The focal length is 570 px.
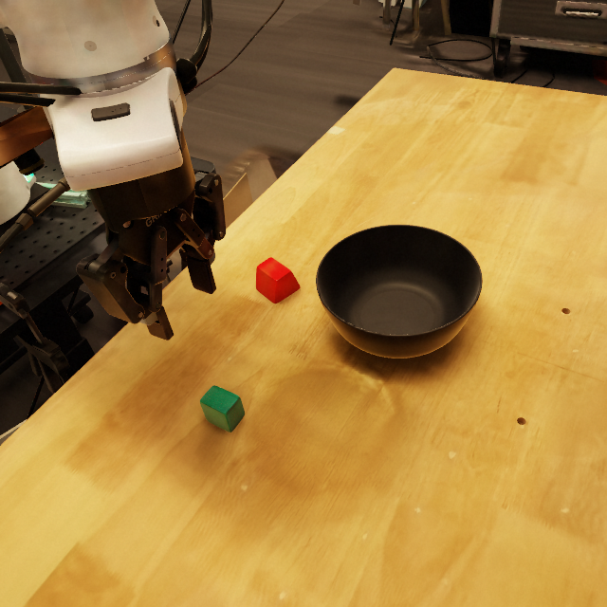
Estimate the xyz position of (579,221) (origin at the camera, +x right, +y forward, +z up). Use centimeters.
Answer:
(35.3, 72.3, 10.5)

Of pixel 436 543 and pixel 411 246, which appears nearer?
pixel 436 543

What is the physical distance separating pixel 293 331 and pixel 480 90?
2.071 feet

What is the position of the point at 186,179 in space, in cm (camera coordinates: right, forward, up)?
(-8.1, 39.1, 8.5)

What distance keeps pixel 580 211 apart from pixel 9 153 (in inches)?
26.13

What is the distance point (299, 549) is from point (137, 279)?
25.8 cm

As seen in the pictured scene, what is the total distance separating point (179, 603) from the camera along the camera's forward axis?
450mm

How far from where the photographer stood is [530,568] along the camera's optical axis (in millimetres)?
440

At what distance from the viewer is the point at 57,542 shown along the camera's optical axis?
1.632 feet

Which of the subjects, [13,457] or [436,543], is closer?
[436,543]

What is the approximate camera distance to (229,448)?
0.545 meters

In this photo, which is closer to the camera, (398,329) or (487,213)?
(398,329)

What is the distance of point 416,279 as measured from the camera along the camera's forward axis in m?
0.666

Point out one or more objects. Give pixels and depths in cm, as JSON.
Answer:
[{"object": "red cube", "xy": [276, 273], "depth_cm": 66.5}, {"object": "green cube", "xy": [217, 410], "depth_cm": 53.6}, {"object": "black bowl", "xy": [404, 276], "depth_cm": 67.2}]

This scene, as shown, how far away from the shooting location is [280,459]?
531mm

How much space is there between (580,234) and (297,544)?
50.9cm

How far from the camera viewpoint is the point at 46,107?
317mm

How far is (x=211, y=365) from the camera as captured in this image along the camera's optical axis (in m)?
0.621
